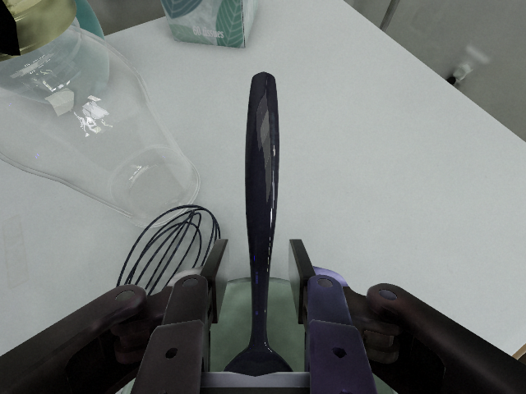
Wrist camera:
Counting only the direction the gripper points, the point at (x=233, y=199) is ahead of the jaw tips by 11.6 cm.
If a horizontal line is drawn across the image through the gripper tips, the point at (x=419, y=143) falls above it.
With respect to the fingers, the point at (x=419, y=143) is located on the right.
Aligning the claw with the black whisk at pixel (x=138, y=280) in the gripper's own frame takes 8.9 cm to the left and 3.5 cm down.
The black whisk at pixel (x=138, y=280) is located 10.0 cm from the end effector's fingertips.
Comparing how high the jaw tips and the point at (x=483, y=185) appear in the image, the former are lower.
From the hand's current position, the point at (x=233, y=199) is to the left.
